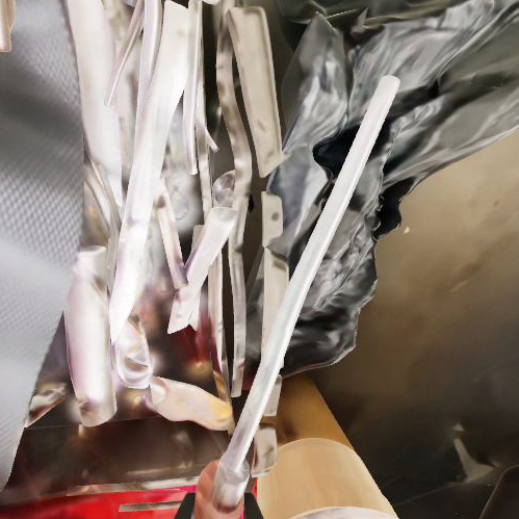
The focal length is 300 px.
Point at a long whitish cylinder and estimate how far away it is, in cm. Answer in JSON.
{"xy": [97, 382], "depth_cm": 18.0}
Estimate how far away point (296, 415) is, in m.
0.225
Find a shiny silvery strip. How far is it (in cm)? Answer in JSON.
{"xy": [160, 121], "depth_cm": 13.7}
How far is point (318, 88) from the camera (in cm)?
14.3
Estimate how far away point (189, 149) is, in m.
0.157
